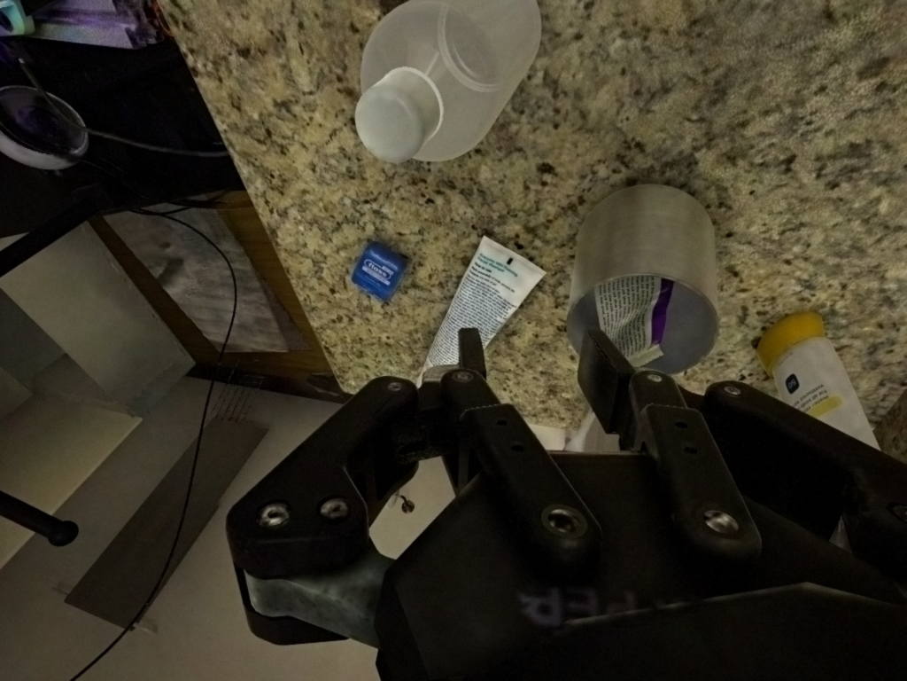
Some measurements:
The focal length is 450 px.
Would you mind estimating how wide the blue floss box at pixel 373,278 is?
0.040 m
